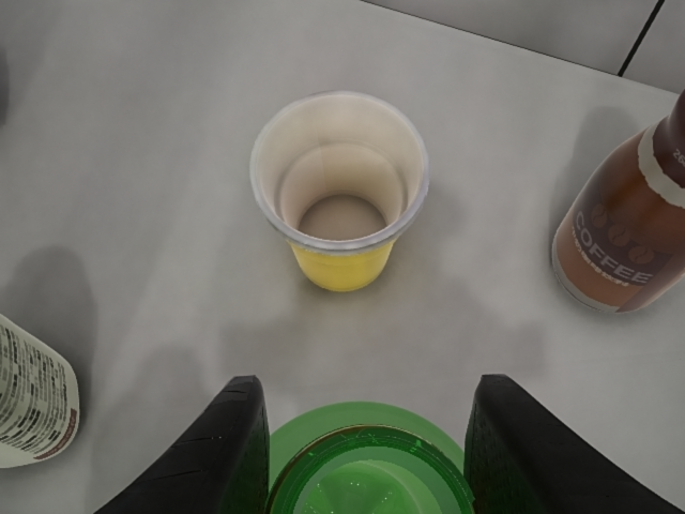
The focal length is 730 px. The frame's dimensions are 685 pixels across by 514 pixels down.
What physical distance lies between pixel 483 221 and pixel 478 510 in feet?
0.97

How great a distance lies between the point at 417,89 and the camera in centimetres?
41.8

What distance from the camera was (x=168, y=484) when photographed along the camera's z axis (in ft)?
0.25

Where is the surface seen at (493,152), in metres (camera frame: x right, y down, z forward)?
(0.084, -0.058, 0.401)

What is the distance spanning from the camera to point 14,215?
1.277ft

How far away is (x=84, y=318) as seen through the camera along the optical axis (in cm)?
36.7

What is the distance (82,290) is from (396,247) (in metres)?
0.16

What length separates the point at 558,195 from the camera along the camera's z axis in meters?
0.39

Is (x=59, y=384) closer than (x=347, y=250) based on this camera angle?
No

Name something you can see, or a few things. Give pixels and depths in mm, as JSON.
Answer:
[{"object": "nested yellow cup", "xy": [320, 145], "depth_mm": 336}]

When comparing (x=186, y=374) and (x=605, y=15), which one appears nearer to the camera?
(x=186, y=374)

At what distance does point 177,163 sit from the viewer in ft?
1.31

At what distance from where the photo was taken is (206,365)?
357 millimetres

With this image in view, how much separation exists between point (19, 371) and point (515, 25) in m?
0.32

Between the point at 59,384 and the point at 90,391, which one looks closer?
the point at 59,384

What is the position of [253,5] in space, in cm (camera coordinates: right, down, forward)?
(-5.4, -15.3, 44.2)

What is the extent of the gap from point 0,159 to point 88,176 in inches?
2.03

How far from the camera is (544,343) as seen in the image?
36.0 cm
